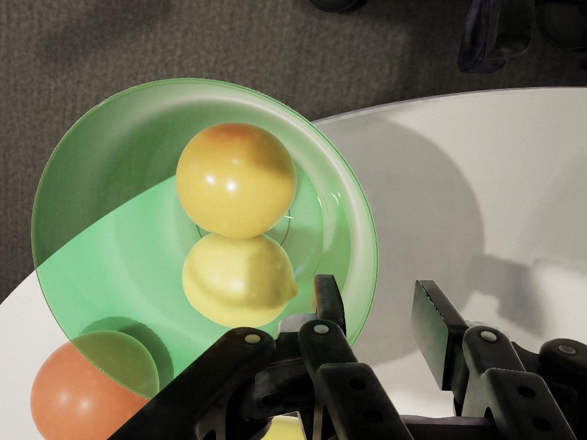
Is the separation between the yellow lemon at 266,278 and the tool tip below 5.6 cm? No
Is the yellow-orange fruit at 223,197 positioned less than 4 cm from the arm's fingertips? No
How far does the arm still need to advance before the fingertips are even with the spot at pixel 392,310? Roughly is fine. About 10 cm
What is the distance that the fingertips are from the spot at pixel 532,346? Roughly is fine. About 16 cm
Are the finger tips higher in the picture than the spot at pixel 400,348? Yes
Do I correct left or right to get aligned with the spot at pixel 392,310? Right
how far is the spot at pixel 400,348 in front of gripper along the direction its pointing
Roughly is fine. About 9 cm
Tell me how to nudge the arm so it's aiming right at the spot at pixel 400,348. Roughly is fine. Right: 4 cm, down: 8 cm
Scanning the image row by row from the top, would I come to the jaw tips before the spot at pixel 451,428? Yes
